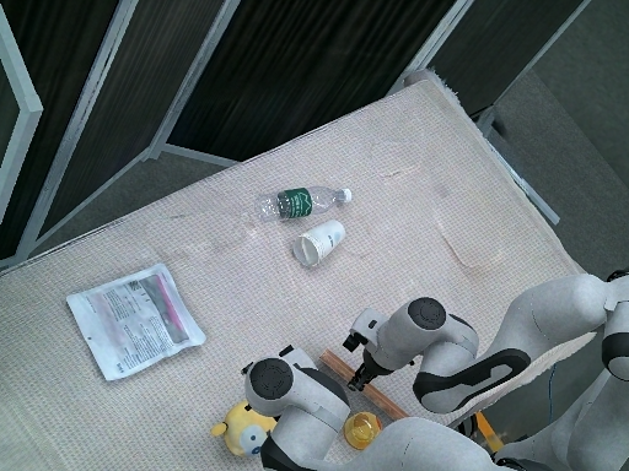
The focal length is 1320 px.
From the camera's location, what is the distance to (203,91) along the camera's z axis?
11.146 feet

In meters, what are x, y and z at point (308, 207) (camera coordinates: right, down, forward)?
(-0.012, -0.059, 2.807)

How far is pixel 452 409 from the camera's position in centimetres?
241.1

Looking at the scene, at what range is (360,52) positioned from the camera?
10.584ft

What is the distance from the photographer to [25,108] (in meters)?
1.548

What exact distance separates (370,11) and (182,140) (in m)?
0.753

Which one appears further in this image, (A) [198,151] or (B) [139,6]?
(A) [198,151]

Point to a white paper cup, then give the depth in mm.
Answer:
(324,234), 2775 mm

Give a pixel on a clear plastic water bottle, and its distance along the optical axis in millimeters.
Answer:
(297, 200), 2792 millimeters

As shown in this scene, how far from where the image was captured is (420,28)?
3.138 m

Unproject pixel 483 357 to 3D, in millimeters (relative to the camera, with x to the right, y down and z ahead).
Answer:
(298, 216, 2323)

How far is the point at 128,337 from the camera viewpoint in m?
2.545

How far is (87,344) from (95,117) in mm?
594

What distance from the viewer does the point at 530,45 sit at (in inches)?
148.63

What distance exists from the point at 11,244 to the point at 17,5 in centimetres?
107.1

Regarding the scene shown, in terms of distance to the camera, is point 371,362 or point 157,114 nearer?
point 371,362

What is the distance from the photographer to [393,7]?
3.078 meters

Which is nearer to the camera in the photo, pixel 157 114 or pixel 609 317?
pixel 609 317

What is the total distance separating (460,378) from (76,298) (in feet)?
2.501
